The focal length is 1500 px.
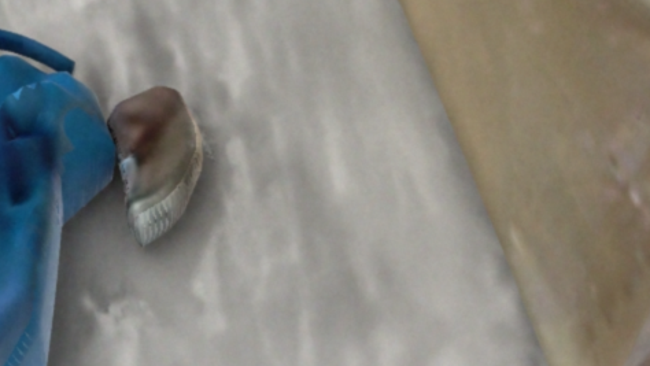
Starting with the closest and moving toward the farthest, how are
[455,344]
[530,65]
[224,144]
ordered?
1. [530,65]
2. [455,344]
3. [224,144]

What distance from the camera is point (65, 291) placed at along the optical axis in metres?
0.475

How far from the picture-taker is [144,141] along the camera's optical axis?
1.576 feet

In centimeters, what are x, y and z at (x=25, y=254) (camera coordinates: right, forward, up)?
(-8.5, 42.5, -2.0)

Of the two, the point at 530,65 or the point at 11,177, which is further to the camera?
the point at 11,177

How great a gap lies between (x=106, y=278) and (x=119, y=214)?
0.024 meters

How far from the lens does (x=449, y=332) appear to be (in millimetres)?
475

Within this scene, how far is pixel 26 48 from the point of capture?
0.483 meters

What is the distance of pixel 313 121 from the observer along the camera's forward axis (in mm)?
511

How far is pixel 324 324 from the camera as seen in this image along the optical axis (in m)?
0.474

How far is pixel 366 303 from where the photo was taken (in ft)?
1.569

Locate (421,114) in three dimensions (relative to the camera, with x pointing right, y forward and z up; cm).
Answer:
(3.3, 51.5, 2.3)

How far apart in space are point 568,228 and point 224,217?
12.3 centimetres

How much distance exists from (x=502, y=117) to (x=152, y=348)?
129mm

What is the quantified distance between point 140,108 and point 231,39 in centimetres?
5.3

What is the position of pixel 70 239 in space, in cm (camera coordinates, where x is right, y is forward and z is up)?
(-8.2, 48.4, -1.8)

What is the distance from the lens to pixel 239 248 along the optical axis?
1.593ft

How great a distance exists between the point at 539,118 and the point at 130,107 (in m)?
0.146

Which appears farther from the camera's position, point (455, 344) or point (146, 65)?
point (146, 65)

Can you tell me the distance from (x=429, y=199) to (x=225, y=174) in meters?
0.068

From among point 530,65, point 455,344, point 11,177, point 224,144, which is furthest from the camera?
point 224,144

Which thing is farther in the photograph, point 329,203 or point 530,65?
point 329,203

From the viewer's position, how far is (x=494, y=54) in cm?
42.7
